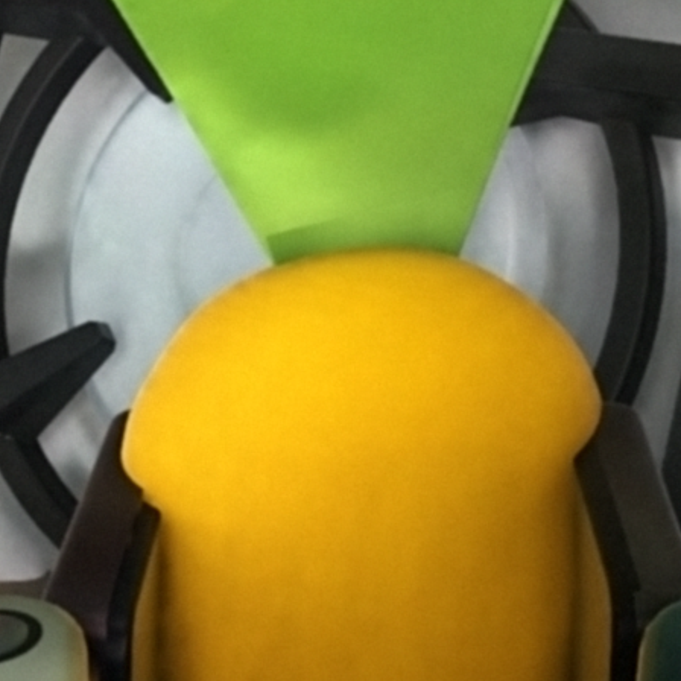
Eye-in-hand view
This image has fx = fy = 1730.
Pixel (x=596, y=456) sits 13.6 centimetres from the camera.
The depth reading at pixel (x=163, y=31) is 12.7 centimetres.
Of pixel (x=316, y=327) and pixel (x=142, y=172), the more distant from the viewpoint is pixel (x=142, y=172).
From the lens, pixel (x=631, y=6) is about 24.5 centimetres away.
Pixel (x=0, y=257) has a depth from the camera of 27.5 centimetres.
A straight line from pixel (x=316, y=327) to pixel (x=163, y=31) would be 2.5 centimetres long.
